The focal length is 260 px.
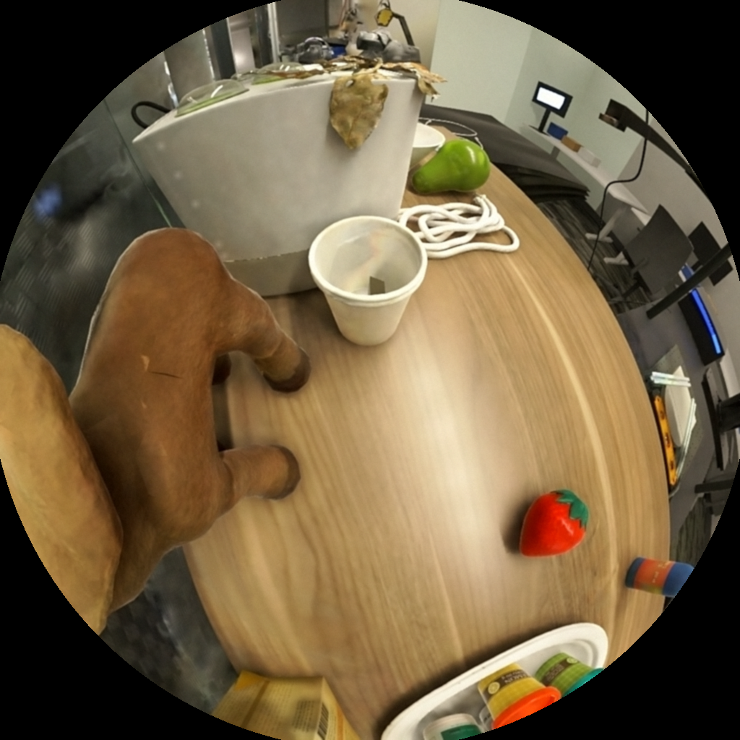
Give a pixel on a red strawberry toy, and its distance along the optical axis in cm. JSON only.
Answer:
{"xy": [563, 509], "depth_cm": 10.5}

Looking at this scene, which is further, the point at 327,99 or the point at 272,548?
the point at 272,548

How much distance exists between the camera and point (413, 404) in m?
0.164

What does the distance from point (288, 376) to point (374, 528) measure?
0.341ft

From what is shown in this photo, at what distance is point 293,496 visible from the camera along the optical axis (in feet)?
0.463

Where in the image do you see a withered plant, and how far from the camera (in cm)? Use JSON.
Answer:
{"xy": [362, 108], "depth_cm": 7.0}

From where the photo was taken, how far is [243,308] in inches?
3.33

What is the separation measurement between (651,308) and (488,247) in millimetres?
676

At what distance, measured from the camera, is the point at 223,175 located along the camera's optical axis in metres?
0.083

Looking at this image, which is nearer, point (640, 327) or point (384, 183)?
point (384, 183)

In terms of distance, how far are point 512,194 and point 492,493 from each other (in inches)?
14.52

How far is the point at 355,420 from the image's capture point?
0.523ft

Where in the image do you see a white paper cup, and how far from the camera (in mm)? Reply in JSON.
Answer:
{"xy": [386, 241], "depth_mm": 145}

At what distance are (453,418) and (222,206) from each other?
18.3 centimetres

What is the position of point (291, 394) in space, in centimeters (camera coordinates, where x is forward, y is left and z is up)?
(16.4, 5.1, -1.6)

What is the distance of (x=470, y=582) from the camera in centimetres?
12.2

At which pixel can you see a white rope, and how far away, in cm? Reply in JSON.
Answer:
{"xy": [472, 225], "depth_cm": 19.9}

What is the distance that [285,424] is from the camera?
0.157 meters

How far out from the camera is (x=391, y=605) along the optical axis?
117 mm

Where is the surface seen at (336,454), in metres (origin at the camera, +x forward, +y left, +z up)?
(0.151, 0.020, -0.051)
